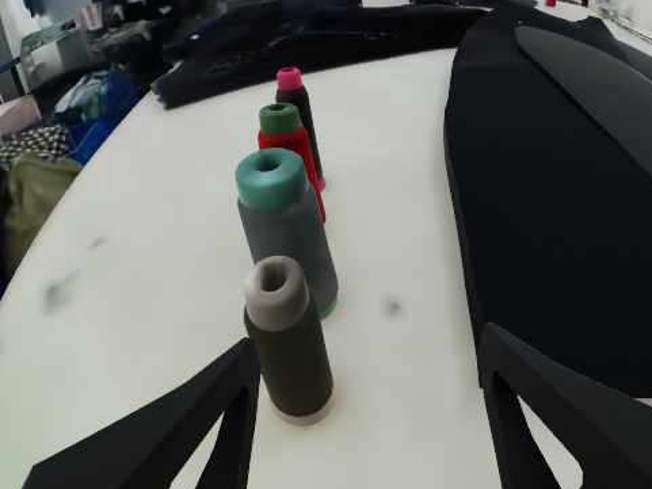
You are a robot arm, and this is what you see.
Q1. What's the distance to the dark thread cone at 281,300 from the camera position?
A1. 13.6 cm from the camera.

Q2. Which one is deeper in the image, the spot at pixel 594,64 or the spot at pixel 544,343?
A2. The spot at pixel 594,64 is the farther one.

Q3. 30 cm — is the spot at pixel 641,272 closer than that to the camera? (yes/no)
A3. yes

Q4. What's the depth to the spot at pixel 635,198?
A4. 23.6 cm, roughly.

